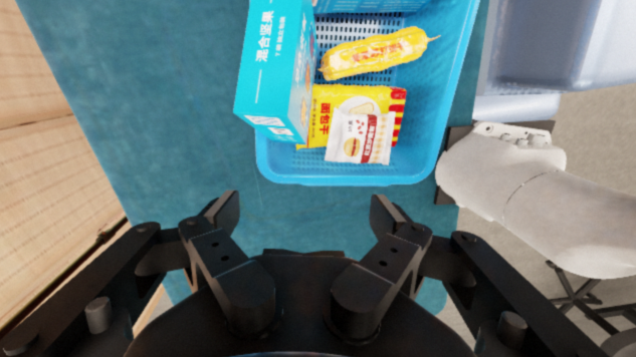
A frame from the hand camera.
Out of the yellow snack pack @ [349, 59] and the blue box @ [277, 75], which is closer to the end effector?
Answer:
When the yellow snack pack @ [349, 59] and the blue box @ [277, 75] are compared by distance to the fingertips, the closer is the blue box.
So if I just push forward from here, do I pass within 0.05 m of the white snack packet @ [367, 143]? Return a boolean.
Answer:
False
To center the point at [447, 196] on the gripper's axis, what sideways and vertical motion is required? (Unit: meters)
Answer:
To center the point at [447, 196] on the tool axis, the gripper moves 0.300 m right and 0.127 m down.
